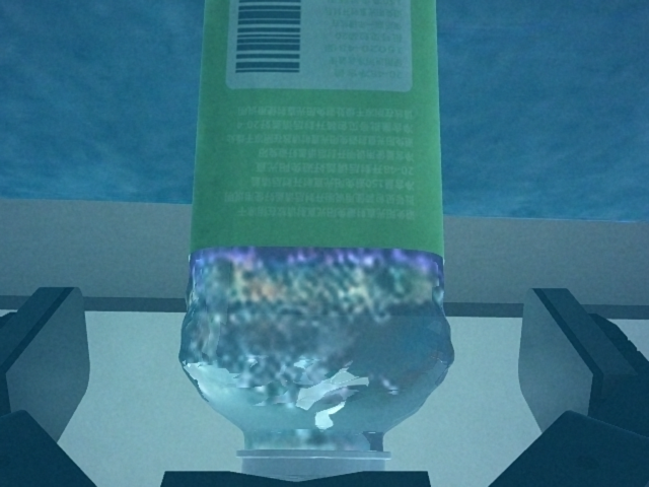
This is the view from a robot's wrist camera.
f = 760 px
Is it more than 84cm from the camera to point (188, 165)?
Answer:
no
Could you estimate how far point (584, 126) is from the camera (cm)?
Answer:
34cm
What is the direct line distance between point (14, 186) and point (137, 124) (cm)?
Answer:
12cm
